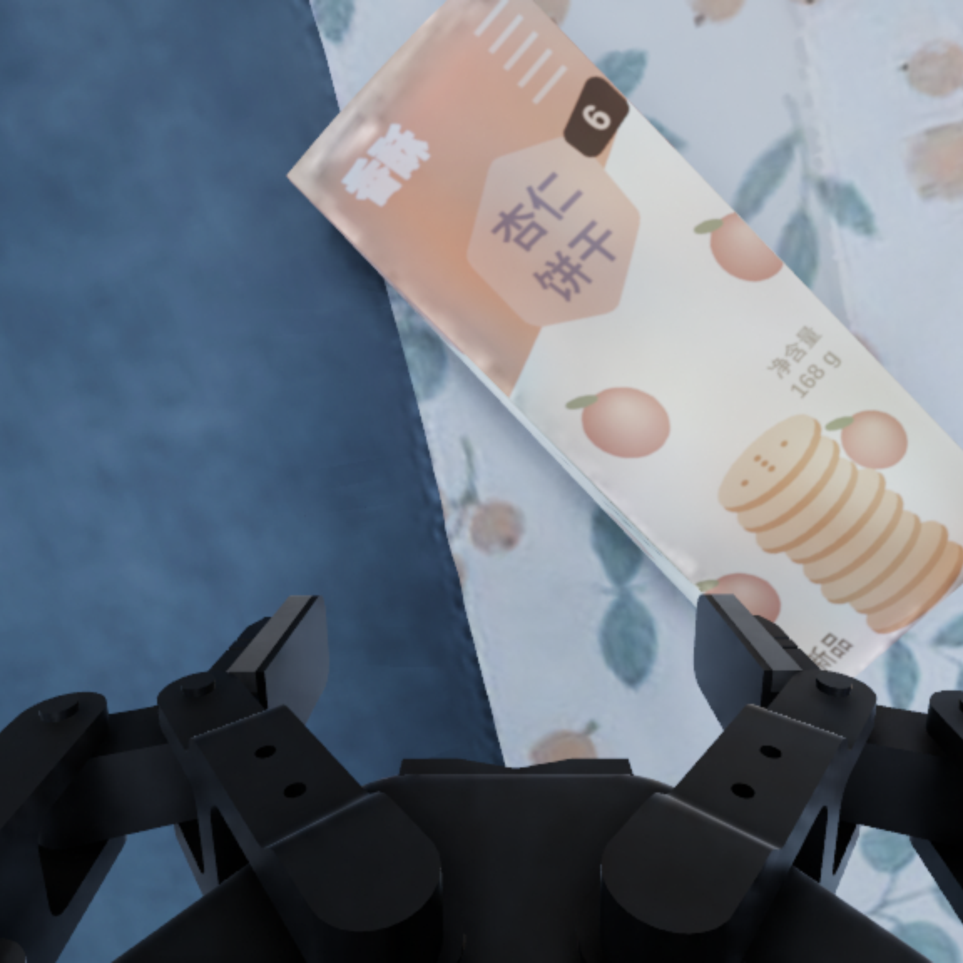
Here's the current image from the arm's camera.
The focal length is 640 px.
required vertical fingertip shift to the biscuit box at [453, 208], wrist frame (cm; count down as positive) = -10.5
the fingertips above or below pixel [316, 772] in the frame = above
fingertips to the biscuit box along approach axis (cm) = 6.3
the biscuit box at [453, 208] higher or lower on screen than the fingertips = higher
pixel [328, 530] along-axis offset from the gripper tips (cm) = 10.5
